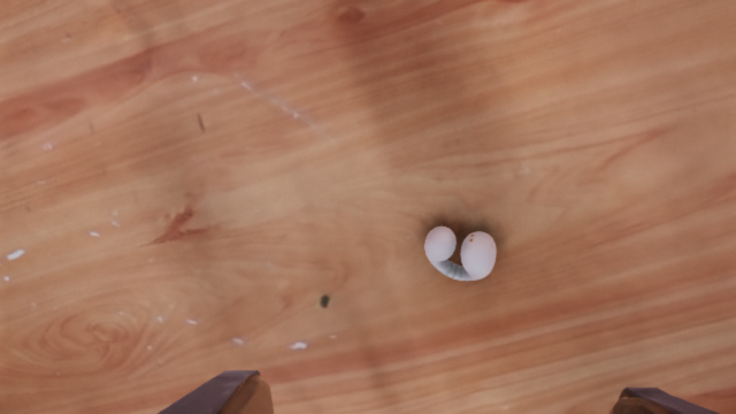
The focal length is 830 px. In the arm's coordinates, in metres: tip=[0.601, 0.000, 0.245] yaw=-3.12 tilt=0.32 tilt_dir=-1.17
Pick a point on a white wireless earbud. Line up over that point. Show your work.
White wireless earbud: at (482, 255)
Where the gripper would land: (464, 27)
Gap right in the image ≈ 0.010 m
Gap up in the image ≈ -0.081 m
Image right, in the arm's axes = (cos(yaw), sin(yaw)) = (cos(-3.12), sin(-3.12)) = (-1.000, -0.022)
Image up, in the arm's axes = (-sin(yaw), cos(yaw)) = (0.022, -1.000)
Move = gap right × image right + gap up × image up = 0.010 × (-1.000, -0.022) + (-0.081) × (0.022, -1.000) = (-0.012, 0.081) m
Target = tip + move = (0.601, 0.000) + (-0.012, 0.081) = (0.589, 0.081) m
Length of the move = √((-0.012)² + 0.081²) = 0.082 m
Lined up to begin with (within 0.02 m)? 0.082 ≥ 0.02, so no
